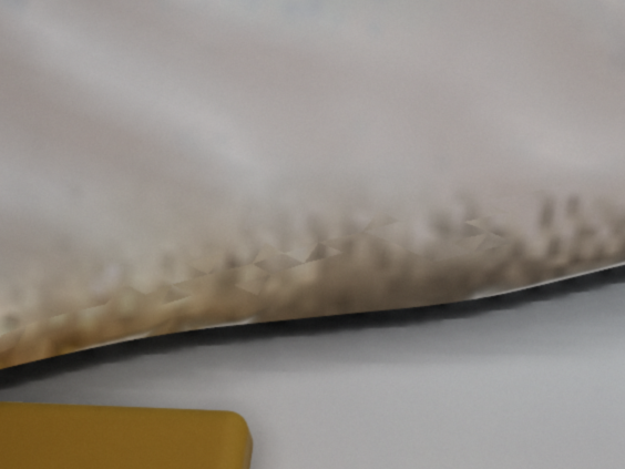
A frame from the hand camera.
distance between the spot at x=37, y=243 and the spot at x=303, y=324 (millimeters): 53
the spot at x=37, y=243 camera range (millimeters): 172
depth reading for the spot at x=448, y=336 (millimeters): 188
the spot at x=95, y=166 camera range (millimeters): 172
camera depth of the spot at x=303, y=324 (millimeters): 192
d(the spot at x=420, y=348, the spot at x=17, y=162) (millimeters): 83
distance camera to the spot at x=420, y=348 (millimeters): 187
